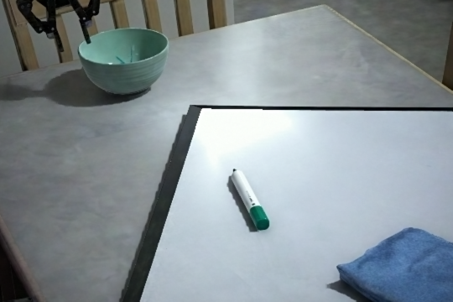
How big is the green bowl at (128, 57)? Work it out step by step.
True size ≈ 13.8 cm
Edge pixels: (80, 62), (165, 62)
Size in pixels = 165 − 80 = 85 px
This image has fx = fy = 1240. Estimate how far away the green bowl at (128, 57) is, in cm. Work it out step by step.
Depth = focal length × true size ÷ size in pixels = 1240 × 13.8 ÷ 85 = 201.3 cm
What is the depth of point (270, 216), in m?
1.65
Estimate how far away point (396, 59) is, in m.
2.08
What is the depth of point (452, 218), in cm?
160.9
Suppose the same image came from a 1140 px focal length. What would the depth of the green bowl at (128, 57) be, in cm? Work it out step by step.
Depth = focal length × true size ÷ size in pixels = 1140 × 13.8 ÷ 85 = 185.1 cm
